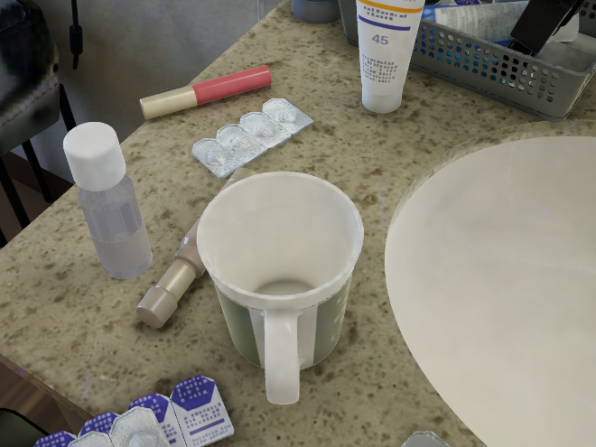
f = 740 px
* **more distant: the beige cosmetic tube at 187,256 or the lip gloss tube at 214,89:** The lip gloss tube
* **proximity winner pixel 371,166 vs the mug at 314,237:** The mug at 314,237
* **sensor-to-grey tray at 549,97 distance:** 633 mm
* **camera depth of pixel 248,427:** 447 mm
* **sensor-to-pixel 55,183 distance:** 1664 mm
